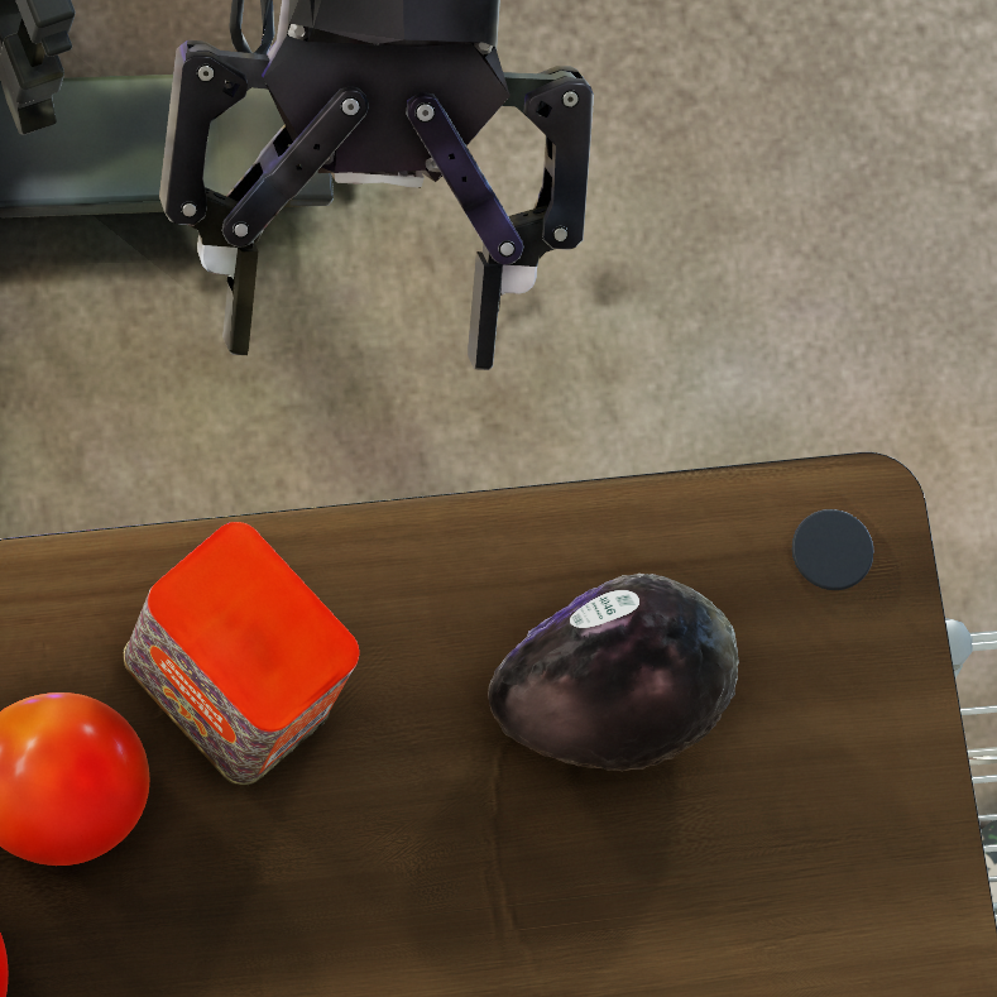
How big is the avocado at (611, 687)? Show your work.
Actual size ≈ 7.8 cm
Edge pixels: (528, 746), (721, 610)
Size in pixels = sqrt((721 - 528)^2 + (746 - 610)^2) = 236 px
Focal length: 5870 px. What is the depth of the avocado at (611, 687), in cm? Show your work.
Distance = focal length * actual size / size in pixels = 5870 * 7.8 / 236 = 194.0 cm
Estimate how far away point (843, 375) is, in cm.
353.8
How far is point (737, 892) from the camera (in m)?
1.989
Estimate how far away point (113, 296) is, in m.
3.457
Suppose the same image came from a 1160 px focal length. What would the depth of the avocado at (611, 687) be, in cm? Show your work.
Distance = focal length * actual size / size in pixels = 1160 * 7.8 / 236 = 38.3 cm
